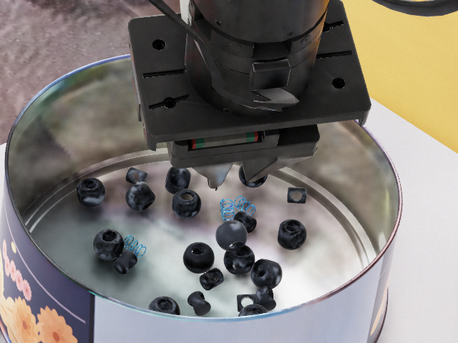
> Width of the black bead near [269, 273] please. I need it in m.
0.015 meters
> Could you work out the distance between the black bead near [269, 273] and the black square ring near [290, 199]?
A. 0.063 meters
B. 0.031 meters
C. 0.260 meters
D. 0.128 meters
A
